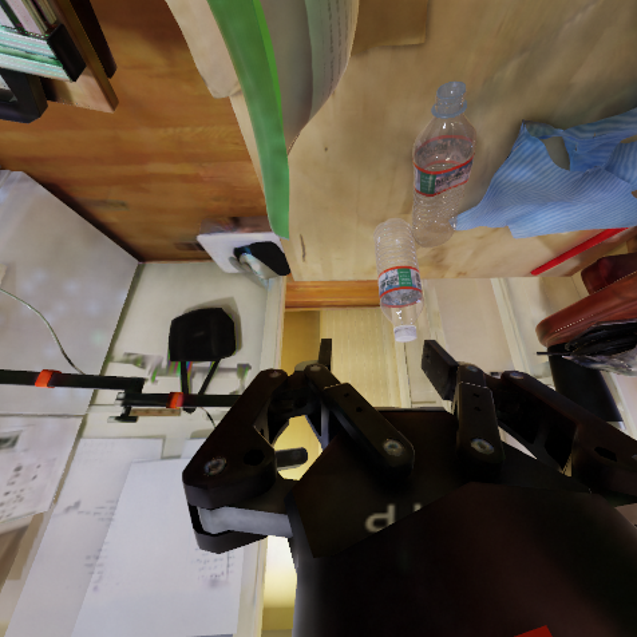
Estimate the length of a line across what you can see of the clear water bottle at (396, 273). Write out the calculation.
Actual size ≈ 6.3 cm
Edges: (377, 277), (419, 270)
Size in pixels = √((419 − 377)² + (277 − 270)²) = 43 px
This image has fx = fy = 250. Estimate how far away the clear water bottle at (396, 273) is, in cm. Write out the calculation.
Depth = focal length × actual size ÷ size in pixels = 250 × 6.3 ÷ 43 = 36.6 cm
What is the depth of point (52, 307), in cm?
136.1
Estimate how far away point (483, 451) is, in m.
0.070
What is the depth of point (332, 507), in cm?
6.1
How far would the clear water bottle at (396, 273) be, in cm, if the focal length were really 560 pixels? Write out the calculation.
Depth = focal length × actual size ÷ size in pixels = 560 × 6.3 ÷ 43 = 82.0 cm
